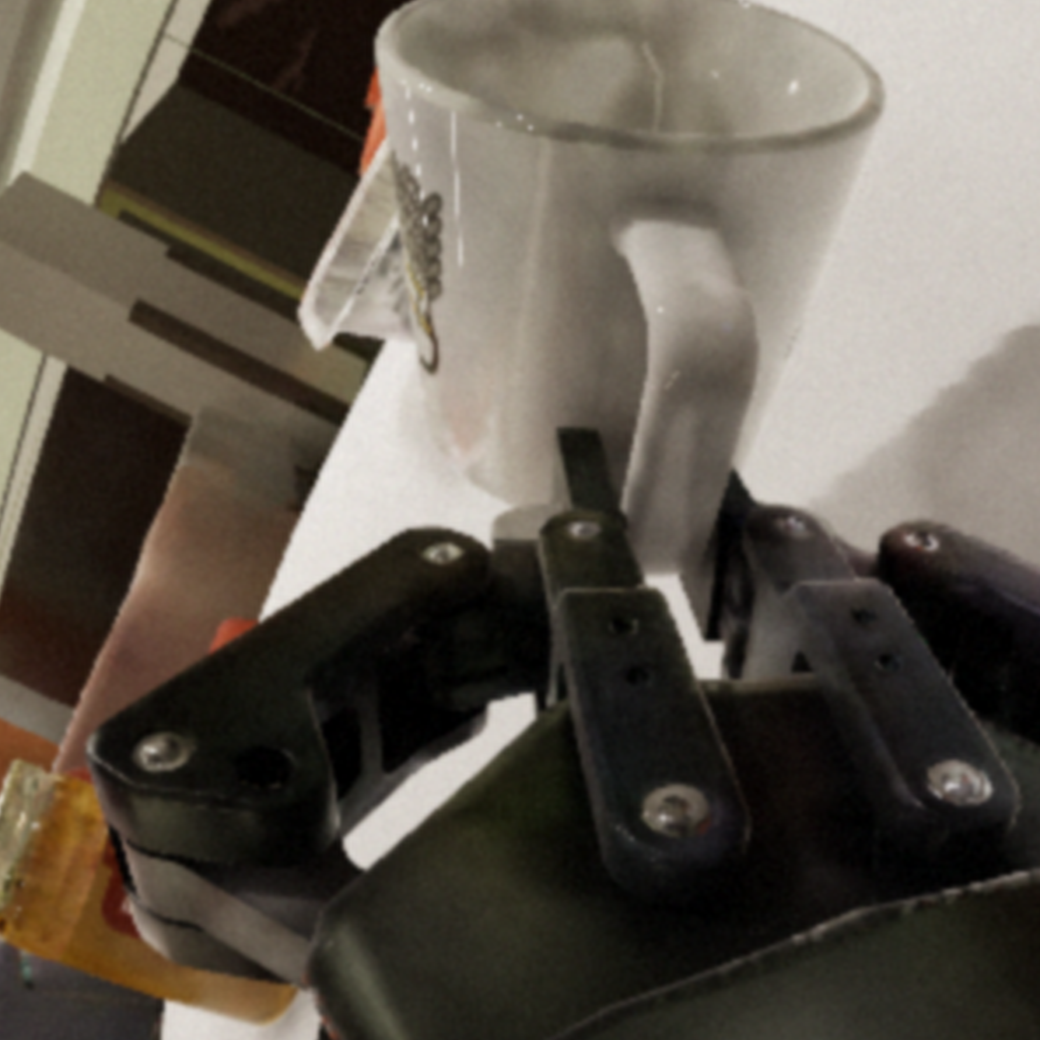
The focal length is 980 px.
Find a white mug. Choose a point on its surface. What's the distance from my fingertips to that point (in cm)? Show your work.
Where the fingertips would meet: at (630, 478), depth ≈ 17.3 cm
White mug: at (569, 201), depth ≈ 14.3 cm
Ahead = object depth - fingertip depth = 14.3 - 17.3 = -3.0 cm
Right of the fingertips ≈ -1.3 cm
Down from the fingertips ≈ -4.4 cm
Distance = √(ahead² + right² + down²) = √((-3.0)² + (-1.3)² + (-4.4)²) = 5.5 cm
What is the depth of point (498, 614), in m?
0.119
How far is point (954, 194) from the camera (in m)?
0.253
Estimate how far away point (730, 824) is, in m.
0.069
